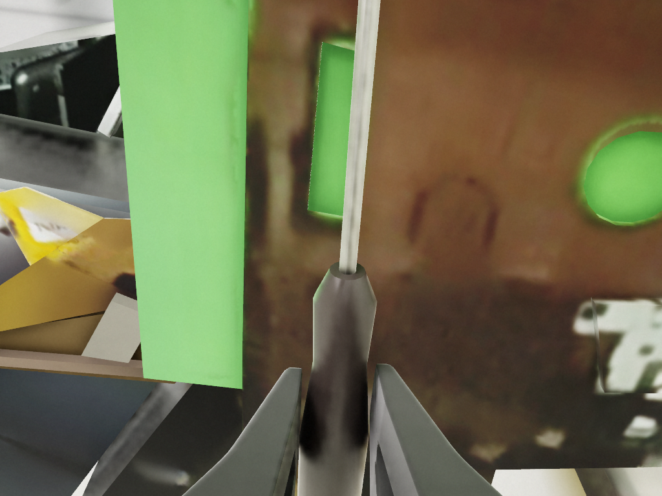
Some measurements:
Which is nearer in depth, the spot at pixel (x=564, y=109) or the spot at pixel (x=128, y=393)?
spot at pixel (x=564, y=109)

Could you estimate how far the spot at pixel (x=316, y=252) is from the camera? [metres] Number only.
0.127

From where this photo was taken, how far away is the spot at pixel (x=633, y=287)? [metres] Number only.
0.131

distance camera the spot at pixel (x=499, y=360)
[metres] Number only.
0.143

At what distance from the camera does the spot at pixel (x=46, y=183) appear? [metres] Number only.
0.411

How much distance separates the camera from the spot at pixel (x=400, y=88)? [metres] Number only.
0.107

